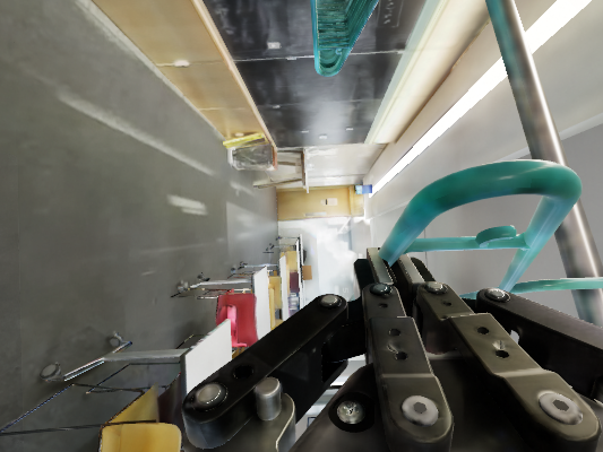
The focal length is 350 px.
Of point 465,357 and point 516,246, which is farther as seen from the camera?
point 516,246

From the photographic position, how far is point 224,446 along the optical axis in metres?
0.076

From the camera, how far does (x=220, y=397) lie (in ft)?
0.254

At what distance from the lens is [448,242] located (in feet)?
0.438

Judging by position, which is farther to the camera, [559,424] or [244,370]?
[244,370]

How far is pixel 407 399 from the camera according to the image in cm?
6.3

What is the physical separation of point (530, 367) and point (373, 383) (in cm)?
3.4

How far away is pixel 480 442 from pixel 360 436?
0.023 m

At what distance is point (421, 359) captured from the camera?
77 mm

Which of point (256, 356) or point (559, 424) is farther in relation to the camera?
point (256, 356)

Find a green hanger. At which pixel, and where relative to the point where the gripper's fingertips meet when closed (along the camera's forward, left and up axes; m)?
[550, 211], offset (-0.068, -0.033, 0.023)

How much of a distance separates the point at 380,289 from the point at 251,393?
5.4cm

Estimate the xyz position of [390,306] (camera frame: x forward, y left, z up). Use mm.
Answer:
(107, -28, -25)

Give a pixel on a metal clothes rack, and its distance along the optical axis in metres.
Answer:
[533, 110], 0.315 metres

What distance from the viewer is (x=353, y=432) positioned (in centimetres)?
6.9

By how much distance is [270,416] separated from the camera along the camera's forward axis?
8.1 centimetres

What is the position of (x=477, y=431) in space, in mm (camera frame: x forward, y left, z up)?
(67, -35, -40)

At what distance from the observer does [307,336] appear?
97mm

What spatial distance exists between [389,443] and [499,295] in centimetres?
6.9
